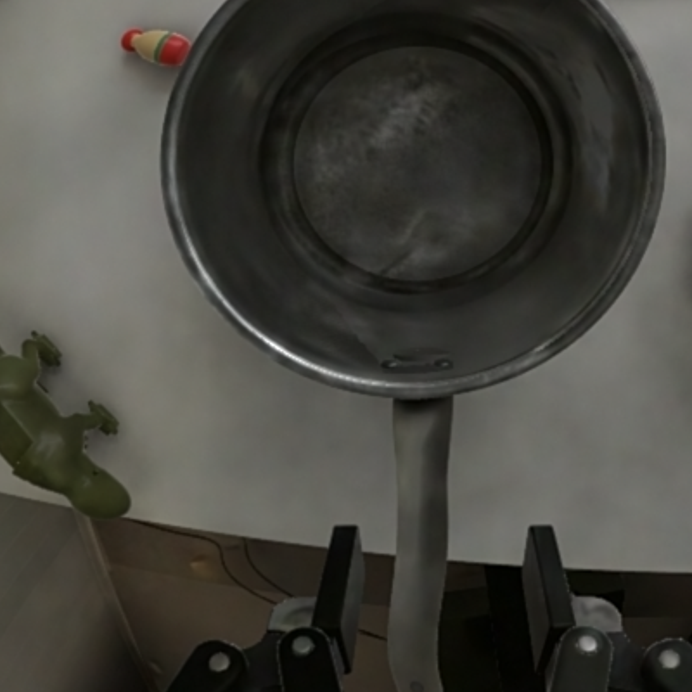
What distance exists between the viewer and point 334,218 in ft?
0.741

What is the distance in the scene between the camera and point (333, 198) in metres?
0.223

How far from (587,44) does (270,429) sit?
0.757 ft

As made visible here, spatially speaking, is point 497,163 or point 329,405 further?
point 329,405

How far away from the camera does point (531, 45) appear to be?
165 millimetres

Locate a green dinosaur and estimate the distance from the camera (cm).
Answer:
(38, 450), 23.3 cm

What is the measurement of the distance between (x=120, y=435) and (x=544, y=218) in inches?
10.31

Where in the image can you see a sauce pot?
[440, 83]

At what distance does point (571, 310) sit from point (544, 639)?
99 millimetres

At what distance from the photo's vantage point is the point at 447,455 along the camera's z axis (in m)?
0.172

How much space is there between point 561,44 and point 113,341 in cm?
25.5

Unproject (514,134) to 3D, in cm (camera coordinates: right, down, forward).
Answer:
(6.8, -9.5, 20.0)

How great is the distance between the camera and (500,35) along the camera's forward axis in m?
0.175

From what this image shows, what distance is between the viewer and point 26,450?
9.04 inches

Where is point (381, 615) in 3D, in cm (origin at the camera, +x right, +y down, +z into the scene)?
(8.4, 76.8, 130.4)

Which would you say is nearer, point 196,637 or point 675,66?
point 675,66

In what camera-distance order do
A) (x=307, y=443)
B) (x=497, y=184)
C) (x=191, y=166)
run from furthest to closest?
(x=307, y=443) > (x=497, y=184) > (x=191, y=166)

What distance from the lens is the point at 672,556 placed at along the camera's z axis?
260 mm

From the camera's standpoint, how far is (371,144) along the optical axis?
213 millimetres
